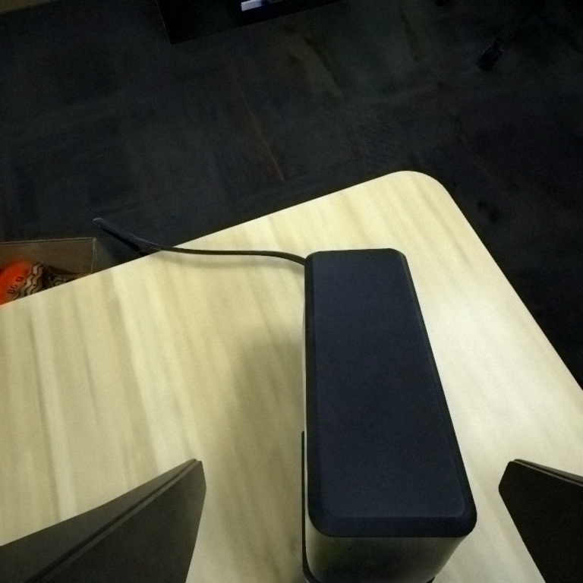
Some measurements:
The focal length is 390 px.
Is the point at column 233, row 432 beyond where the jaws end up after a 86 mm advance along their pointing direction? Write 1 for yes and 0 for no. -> 0
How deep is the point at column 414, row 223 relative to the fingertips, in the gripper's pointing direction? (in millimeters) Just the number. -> 113
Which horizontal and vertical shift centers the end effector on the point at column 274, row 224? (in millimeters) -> left 24 / up 24
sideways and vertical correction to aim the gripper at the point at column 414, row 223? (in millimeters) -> right 43 / up 25
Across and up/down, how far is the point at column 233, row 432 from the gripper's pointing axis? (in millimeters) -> left 38 / down 33
